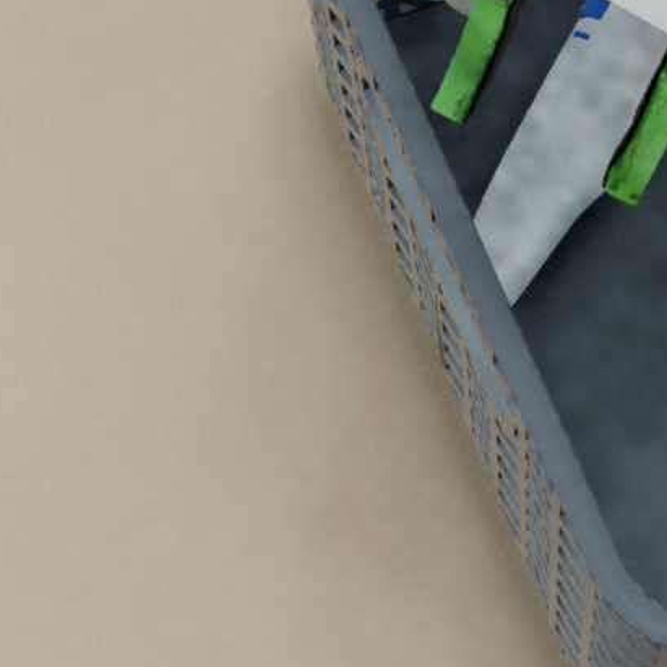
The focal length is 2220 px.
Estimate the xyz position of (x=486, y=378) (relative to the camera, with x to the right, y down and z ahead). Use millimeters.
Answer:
(31, 9, 457)

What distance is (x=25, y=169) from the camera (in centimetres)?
57.4

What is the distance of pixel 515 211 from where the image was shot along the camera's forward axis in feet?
1.75

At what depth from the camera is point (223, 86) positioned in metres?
0.58

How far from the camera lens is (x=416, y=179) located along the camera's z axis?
449mm

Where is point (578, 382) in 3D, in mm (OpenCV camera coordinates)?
(59, 12, 530)

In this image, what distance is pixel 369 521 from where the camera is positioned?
1.708ft

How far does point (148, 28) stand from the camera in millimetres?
592

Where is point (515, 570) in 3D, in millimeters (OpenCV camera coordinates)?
(42, 55, 512)

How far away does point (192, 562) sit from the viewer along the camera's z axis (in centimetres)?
52.0

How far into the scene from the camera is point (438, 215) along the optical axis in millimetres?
417

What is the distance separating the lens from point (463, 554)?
51.5 centimetres
